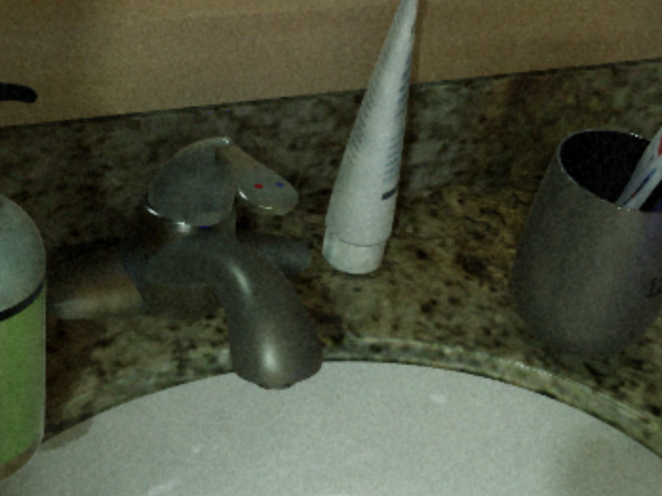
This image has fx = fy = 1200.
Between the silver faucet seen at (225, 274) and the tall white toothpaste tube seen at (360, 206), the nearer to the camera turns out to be the silver faucet.
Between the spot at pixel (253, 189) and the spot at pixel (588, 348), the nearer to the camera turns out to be the spot at pixel (253, 189).
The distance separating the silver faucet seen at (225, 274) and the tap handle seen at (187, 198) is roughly 56 millimeters.
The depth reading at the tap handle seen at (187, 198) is 592 millimeters.
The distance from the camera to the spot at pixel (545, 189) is 626 millimeters.
